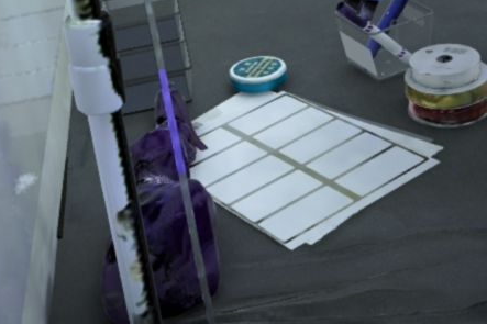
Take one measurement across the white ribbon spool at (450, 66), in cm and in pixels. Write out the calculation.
Actual size: about 7.8 cm
Opposite edges: (411, 66), (479, 66)
Size in the image = 479 - 411 = 68 px
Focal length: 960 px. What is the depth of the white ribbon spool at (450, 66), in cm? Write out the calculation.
Distance from the camera = focal length * actual size / size in the image = 960 * 7.8 / 68 = 110.1 cm
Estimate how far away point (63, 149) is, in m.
1.22
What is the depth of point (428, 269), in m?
0.89
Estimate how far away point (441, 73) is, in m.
1.12
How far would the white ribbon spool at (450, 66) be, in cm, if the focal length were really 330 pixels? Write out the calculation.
Distance from the camera = focal length * actual size / size in the image = 330 * 7.8 / 68 = 37.9 cm
